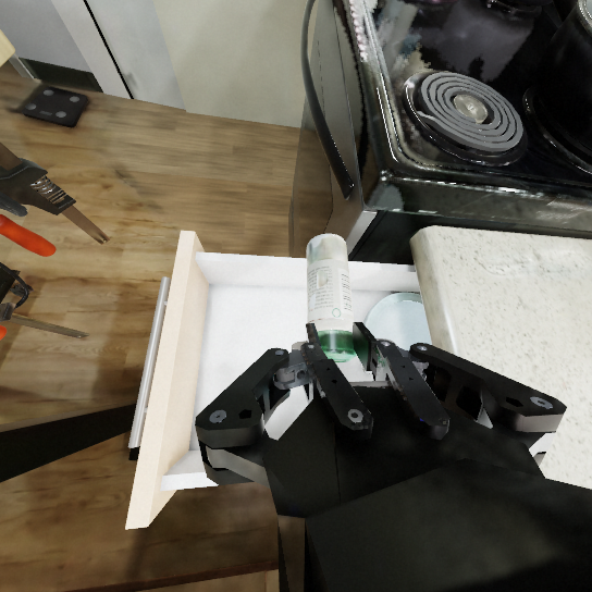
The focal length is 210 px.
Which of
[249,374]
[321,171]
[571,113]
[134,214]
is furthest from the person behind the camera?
[134,214]

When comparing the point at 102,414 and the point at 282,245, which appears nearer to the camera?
the point at 102,414

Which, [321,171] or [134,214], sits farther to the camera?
[134,214]

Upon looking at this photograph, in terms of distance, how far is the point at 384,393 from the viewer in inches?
3.37

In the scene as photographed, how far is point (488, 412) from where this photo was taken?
0.259 ft

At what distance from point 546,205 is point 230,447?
412 millimetres

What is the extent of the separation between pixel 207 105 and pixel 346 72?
1.61 metres

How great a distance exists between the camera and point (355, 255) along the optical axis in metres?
0.36

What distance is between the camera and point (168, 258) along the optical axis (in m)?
1.13

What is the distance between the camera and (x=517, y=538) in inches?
1.00

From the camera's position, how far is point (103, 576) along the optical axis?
26.15 inches

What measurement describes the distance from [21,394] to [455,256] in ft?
4.86

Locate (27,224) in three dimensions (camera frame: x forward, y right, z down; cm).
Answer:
(110.2, -133.0, -33.9)

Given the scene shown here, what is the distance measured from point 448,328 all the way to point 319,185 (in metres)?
0.42

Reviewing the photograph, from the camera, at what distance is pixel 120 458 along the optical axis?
2.592ft

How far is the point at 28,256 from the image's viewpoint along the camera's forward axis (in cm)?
104.4

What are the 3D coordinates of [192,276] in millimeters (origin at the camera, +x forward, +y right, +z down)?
(271, -130, -20)

